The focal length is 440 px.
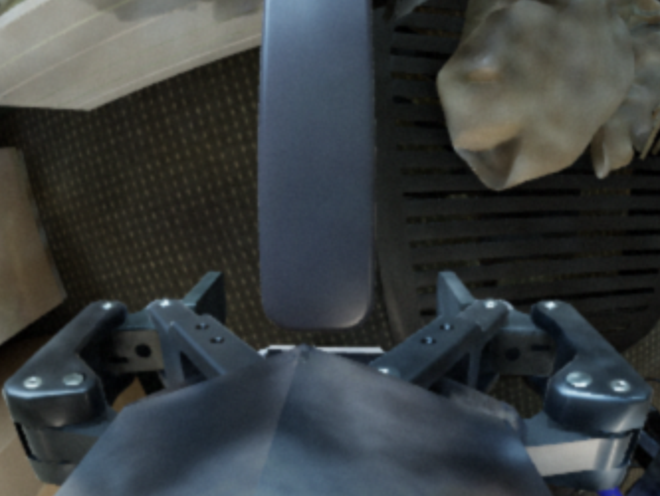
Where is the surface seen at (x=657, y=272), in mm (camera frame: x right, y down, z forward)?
(434, 50, 474)

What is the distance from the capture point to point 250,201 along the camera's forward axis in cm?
89.8

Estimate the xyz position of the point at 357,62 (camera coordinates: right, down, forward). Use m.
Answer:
(0.012, -0.080, 0.177)

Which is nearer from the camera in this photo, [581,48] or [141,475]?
[141,475]

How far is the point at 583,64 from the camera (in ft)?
1.116

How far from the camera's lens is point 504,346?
0.405 feet

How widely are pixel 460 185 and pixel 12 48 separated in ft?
1.626

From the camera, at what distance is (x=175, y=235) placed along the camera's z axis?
3.018ft

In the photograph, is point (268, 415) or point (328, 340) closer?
point (268, 415)

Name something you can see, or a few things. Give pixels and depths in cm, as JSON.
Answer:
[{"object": "beige cloth", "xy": [520, 54], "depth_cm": 34.6}]

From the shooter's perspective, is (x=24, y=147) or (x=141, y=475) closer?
(x=141, y=475)

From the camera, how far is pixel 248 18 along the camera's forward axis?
52.2 cm

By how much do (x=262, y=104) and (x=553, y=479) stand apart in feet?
0.559

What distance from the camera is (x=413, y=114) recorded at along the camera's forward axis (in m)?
0.431

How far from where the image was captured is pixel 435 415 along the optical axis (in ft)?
0.161

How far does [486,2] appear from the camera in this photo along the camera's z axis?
40.1 cm

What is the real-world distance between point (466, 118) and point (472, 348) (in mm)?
331

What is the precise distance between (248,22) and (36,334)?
39.15 inches
